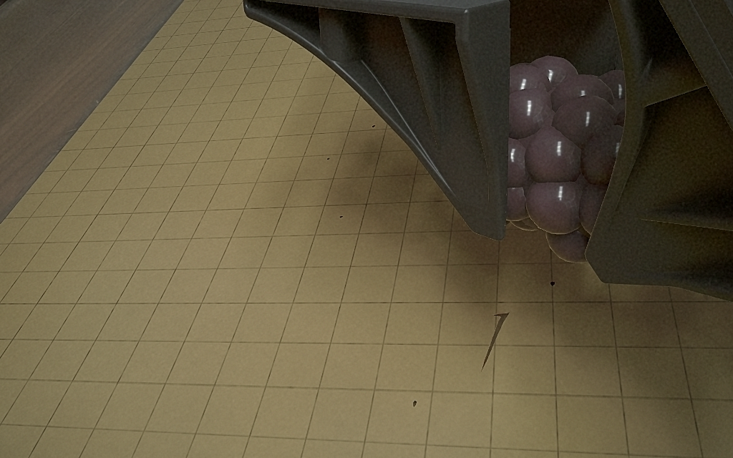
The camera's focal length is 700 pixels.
At what distance from the camera does the spot at pixel 340,293 appear?
=> roughly 35.1 centimeters
Which of these is closer to the viewer: the spot at pixel 545,435 or the spot at pixel 636,46?
=> the spot at pixel 636,46
How much distance separates the camera from the spot at pixel 478,321?
=> roughly 32.1 centimeters
